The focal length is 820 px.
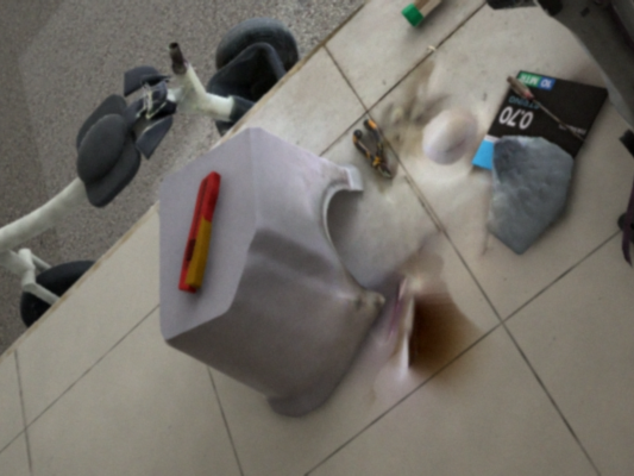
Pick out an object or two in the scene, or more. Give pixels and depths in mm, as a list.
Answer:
- red yellow utility knife (195,261): 933 mm
- yellow black pliers (377,167): 1098 mm
- pale plastic stool (248,324): 917 mm

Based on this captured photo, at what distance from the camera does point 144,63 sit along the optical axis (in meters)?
2.28

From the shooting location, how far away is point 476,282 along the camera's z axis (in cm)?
94.6

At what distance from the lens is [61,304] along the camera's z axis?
1478 millimetres

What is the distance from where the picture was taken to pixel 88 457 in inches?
50.14

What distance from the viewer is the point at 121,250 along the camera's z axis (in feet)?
4.66

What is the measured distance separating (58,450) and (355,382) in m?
0.59

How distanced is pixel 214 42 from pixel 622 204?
1427 mm

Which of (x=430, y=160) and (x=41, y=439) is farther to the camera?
(x=41, y=439)

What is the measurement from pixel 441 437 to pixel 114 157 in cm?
89.1

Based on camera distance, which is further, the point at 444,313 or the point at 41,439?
the point at 41,439

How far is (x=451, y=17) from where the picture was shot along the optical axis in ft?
3.70

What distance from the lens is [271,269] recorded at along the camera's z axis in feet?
3.03

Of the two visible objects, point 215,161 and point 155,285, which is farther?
point 155,285

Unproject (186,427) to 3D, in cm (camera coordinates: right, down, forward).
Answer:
(-18.5, 26.9, 116.2)

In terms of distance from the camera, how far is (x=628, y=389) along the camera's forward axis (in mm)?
792

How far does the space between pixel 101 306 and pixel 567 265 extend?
0.83 m

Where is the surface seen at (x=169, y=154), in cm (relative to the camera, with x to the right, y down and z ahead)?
(-36.8, -21.0, 205.0)
